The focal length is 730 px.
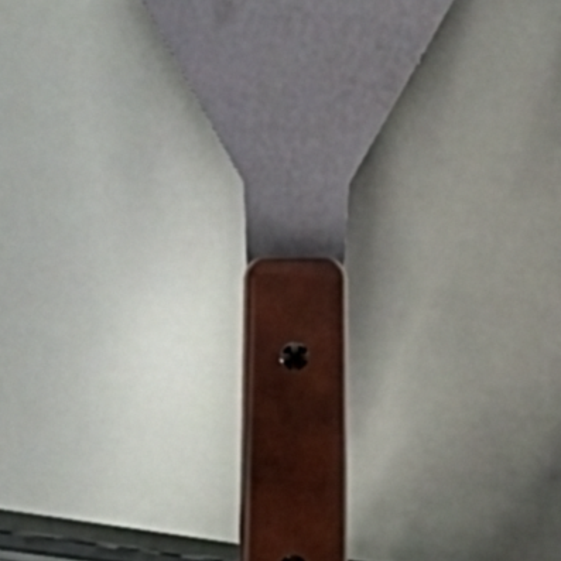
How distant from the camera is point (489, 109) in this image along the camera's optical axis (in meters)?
0.168

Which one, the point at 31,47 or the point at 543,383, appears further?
the point at 543,383

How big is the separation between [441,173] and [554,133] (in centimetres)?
2.7

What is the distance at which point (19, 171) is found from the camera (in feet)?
0.588

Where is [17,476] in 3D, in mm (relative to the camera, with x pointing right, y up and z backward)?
(-85, -64, -232)

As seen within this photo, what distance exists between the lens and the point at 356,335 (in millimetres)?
201

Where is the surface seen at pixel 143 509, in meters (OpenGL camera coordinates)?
(-0.046, -0.077, -0.239)

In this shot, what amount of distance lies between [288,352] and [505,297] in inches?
3.09

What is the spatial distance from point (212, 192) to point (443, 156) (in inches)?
2.21

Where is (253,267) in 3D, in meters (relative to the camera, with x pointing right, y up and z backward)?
(-0.005, 0.002, -0.144)

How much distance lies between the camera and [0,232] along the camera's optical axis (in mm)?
188

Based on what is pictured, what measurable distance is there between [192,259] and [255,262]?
0.048 metres

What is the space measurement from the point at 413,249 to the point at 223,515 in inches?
4.52

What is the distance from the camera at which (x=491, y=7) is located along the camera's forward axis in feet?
0.516

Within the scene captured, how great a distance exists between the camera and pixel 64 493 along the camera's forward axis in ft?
0.774

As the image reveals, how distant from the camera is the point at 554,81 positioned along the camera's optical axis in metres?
0.165

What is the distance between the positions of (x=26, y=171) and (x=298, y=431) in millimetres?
93

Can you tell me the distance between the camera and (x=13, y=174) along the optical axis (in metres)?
0.180

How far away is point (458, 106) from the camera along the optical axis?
6.62 inches
